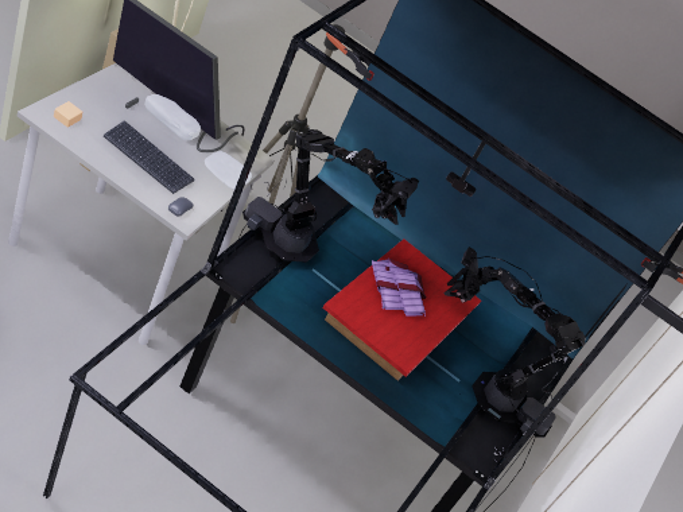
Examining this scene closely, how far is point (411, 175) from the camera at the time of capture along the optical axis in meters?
4.060

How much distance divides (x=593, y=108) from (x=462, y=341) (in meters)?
0.967

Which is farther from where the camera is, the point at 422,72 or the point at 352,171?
the point at 352,171

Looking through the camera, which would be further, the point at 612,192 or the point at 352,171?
the point at 352,171

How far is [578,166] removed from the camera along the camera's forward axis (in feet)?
12.064

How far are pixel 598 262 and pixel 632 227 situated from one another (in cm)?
20.1

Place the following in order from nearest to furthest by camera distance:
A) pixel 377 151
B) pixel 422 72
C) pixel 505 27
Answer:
pixel 505 27
pixel 422 72
pixel 377 151

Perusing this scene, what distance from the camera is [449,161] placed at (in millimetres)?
3939

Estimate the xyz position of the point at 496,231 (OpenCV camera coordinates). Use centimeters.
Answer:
(56.1, -9.0, 398.9)

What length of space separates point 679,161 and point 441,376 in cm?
107.8

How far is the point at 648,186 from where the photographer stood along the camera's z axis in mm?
3572

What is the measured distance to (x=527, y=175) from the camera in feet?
12.474

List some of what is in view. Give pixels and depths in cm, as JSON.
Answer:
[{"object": "board", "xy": [352, 306], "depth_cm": 378.4}, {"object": "striped garment", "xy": [400, 286], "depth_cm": 386.9}, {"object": "computer keyboard", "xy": [119, 138], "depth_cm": 407.0}]

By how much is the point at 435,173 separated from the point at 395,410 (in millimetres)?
896

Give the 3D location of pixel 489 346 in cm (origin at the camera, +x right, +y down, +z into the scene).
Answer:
(53.7, 33.0, 399.6)

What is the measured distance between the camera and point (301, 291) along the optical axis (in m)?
3.864

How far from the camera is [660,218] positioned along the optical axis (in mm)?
3606

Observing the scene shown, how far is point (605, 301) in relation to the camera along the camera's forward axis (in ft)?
12.749
